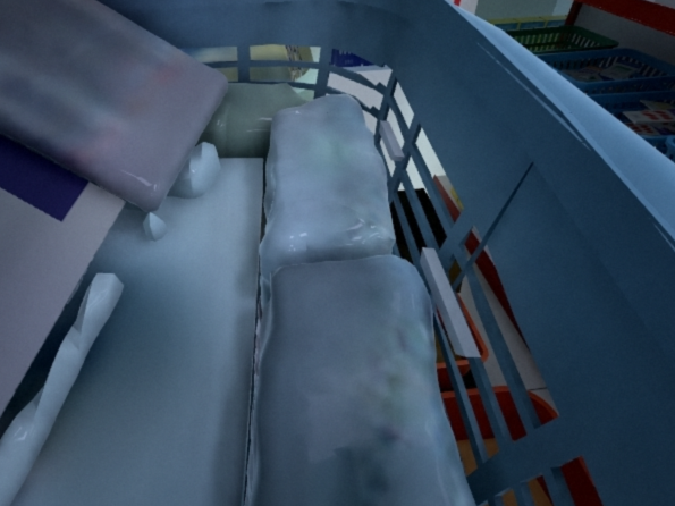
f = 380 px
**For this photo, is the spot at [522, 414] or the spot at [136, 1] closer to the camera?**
The spot at [522, 414] is closer to the camera.

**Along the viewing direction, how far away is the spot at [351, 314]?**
The spot at [351, 314] sits about 8.0 centimeters away.

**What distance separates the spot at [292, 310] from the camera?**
About 8.0 centimeters from the camera.

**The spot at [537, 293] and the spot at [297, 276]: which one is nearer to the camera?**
The spot at [537, 293], I think.

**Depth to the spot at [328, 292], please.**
It's 8.4 centimeters away.

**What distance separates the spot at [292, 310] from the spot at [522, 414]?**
Close to 4.5 centimeters.

